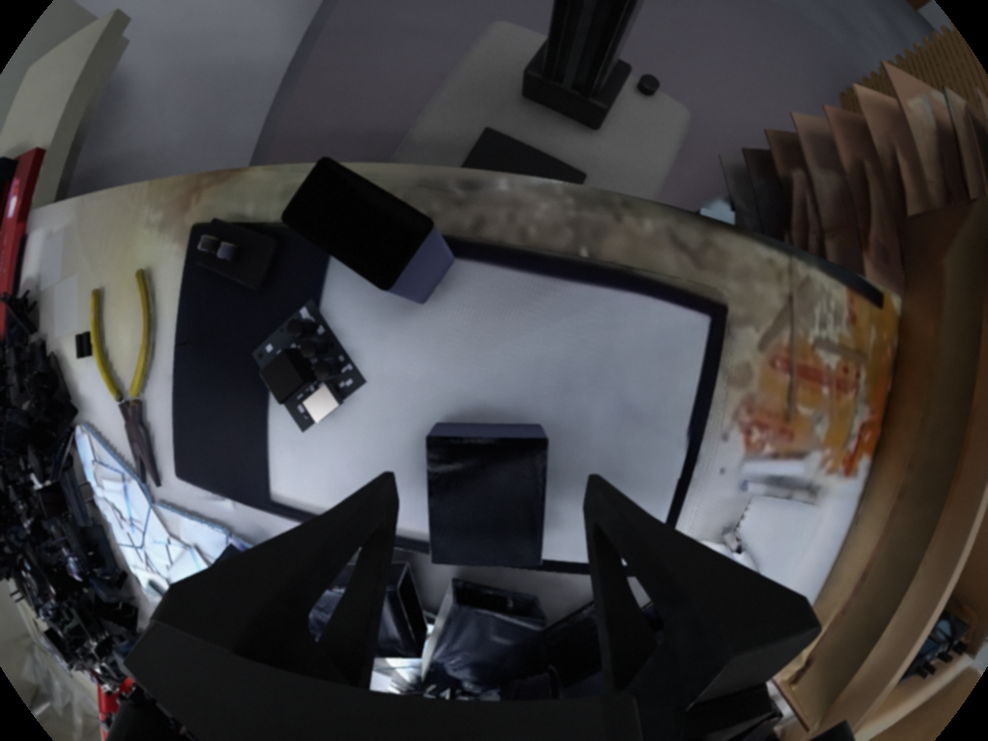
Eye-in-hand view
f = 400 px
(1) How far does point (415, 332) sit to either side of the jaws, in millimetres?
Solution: 30 millimeters left
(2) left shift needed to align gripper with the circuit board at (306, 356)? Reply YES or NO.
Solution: YES
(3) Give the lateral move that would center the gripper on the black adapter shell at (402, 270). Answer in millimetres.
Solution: 23 millimeters left
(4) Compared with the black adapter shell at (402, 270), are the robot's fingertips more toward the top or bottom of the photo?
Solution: bottom
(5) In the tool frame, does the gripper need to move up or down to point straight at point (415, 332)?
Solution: up
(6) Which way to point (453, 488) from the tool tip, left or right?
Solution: left
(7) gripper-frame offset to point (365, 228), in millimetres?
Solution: 51 millimeters left, 71 millimeters up, 66 millimeters forward
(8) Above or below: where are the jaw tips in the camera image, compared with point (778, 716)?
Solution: above
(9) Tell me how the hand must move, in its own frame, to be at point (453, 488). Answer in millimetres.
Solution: 13 millimeters left, 12 millimeters down, 14 millimeters forward
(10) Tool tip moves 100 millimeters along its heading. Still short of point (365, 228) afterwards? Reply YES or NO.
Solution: NO
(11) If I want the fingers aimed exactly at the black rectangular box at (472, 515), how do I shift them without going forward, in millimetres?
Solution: 7 millimeters left, 22 millimeters down
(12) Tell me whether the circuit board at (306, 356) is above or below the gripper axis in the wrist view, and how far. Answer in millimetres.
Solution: 27 millimeters up
